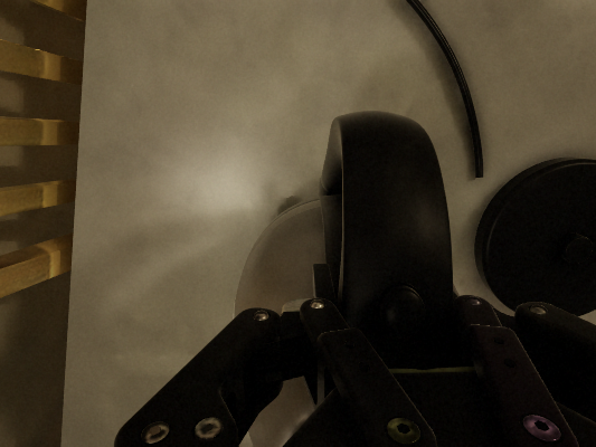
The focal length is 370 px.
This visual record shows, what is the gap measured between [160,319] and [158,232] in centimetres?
9.2

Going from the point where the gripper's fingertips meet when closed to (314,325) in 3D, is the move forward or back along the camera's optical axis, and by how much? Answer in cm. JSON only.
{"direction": "back", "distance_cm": 6.0}

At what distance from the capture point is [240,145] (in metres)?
0.337

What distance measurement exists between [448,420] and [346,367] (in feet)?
0.078

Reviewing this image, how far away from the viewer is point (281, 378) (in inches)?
4.65

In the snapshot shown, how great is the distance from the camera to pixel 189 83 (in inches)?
12.70

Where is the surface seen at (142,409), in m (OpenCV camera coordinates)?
(-0.033, 0.040, 0.080)

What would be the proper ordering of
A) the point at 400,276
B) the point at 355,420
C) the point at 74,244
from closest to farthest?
the point at 355,420, the point at 400,276, the point at 74,244

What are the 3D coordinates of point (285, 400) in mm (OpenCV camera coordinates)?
(-5, 71, 149)

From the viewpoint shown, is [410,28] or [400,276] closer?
[400,276]

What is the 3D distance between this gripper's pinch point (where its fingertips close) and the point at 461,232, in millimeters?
231

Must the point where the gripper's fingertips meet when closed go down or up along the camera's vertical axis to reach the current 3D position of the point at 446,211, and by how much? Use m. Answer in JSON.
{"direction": "up", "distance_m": 0.031}

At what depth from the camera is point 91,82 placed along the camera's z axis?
322 millimetres

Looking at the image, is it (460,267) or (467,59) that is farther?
(460,267)

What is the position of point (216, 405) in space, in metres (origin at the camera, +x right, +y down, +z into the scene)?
(-0.018, 0.039, 0.081)

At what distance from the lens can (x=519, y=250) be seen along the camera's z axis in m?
0.343

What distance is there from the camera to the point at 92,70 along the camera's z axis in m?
0.319

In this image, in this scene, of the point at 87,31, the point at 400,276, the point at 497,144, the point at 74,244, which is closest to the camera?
the point at 400,276

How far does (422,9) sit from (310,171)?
0.522ft

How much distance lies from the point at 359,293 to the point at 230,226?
25.4 centimetres

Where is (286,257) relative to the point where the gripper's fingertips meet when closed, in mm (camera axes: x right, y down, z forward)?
(-39, -7, 44)

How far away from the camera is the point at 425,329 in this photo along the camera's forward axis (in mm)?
119

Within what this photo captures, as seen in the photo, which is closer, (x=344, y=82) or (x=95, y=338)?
(x=344, y=82)

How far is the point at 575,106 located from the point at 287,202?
27.4 cm

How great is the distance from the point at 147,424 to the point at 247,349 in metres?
0.032

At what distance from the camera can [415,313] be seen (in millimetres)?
111

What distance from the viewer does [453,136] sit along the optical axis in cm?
33.7
